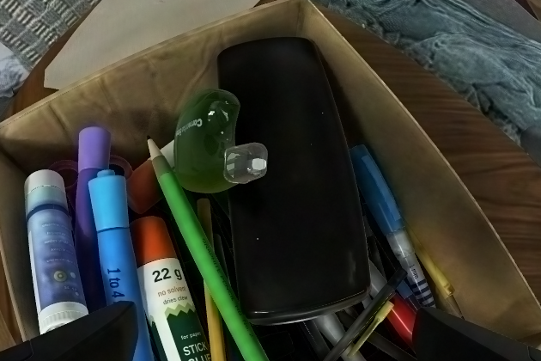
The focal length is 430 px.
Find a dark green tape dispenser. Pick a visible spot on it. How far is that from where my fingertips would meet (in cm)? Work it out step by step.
Where the fingertips would meet: at (278, 327), depth ≈ 10.7 cm
Dark green tape dispenser: at (204, 112), depth ≈ 18.7 cm
Ahead = object depth - fingertip depth = 18.7 - 10.7 = 8.0 cm
Right of the fingertips ≈ -3.0 cm
Down from the fingertips ≈ -7.6 cm
Straight-line distance = √(ahead² + right² + down²) = √(8.0² + (-3.0)² + (-7.6)²) = 11.4 cm
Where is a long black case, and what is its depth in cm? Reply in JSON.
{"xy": [310, 235], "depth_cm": 18.3}
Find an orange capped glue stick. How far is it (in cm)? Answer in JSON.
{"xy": [165, 308], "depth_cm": 18.3}
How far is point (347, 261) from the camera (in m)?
0.178
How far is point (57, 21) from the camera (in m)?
0.744
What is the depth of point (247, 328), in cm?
17.6
